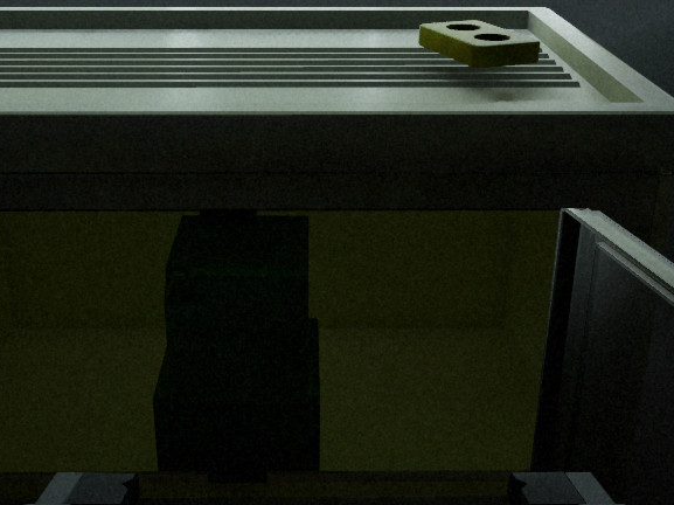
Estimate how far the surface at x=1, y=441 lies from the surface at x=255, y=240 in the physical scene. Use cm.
15.4 centimeters.

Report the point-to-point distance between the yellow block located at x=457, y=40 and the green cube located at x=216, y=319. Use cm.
12.6 centimeters.

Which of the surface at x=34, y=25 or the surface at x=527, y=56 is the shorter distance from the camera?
The surface at x=527, y=56.

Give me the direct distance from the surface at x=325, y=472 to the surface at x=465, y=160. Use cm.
12.4 centimeters.

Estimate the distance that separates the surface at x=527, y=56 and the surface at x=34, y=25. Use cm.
22.6 centimeters.

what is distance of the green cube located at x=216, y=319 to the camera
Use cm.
31.6 centimeters.

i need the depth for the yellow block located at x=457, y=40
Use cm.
33.1 centimeters.

